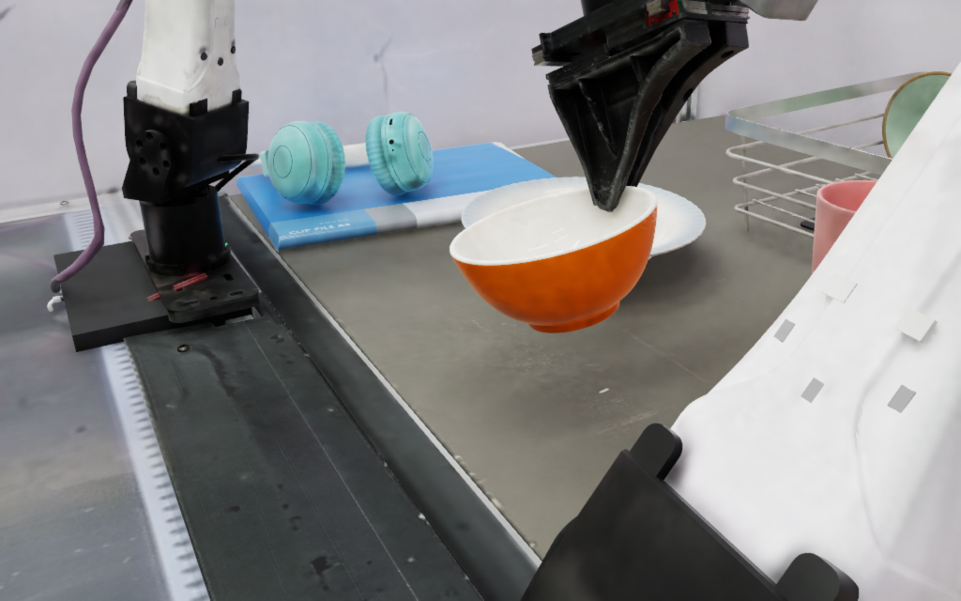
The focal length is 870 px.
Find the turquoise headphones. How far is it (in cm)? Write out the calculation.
Position in the image: (398, 162)
Opposite edges: (262, 167), (432, 151)
Span in the image = √((432 − 262)² + (167 − 151)²) = 171 px
True span ≈ 17.3 cm
Distance from the camera = focal length × true span / span in the image = 870 × 17.3 / 171 = 88.0 cm
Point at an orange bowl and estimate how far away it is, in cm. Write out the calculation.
Position in the image: (530, 276)
Opposite edges: (471, 285), (653, 239)
Span in the image = √((653 − 471)² + (285 − 239)²) = 188 px
True span ≈ 10.0 cm
Distance from the camera = focal length × true span / span in the image = 870 × 10.0 / 188 = 46.3 cm
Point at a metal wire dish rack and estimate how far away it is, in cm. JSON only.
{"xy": [789, 140], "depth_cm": 72.4}
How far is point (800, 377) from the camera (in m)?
0.195
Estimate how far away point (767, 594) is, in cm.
17.6
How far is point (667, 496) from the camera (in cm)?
20.4
